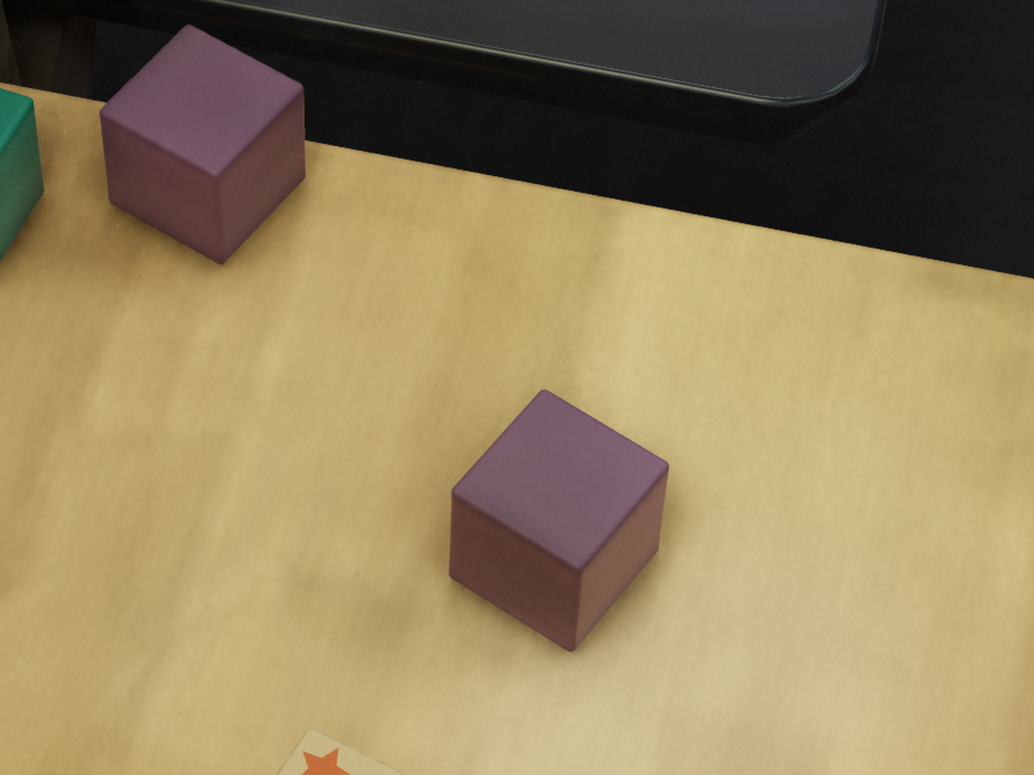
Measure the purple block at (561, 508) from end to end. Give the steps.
Actual size ~ 3.5 cm
Opposite edges: (499, 608), (612, 428)
Size in pixels = sqrt((612 - 499)**2 + (608 - 428)**2) = 213 px
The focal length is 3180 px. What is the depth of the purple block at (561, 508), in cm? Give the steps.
Depth = focal length * actual size / size in pixels = 3180 * 3.5 / 213 = 52.3 cm
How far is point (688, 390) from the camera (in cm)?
54.9
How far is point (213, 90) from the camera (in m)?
0.550
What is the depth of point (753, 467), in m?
0.540
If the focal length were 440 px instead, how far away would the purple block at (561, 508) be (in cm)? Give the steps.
Depth = focal length * actual size / size in pixels = 440 * 3.5 / 213 = 7.2 cm
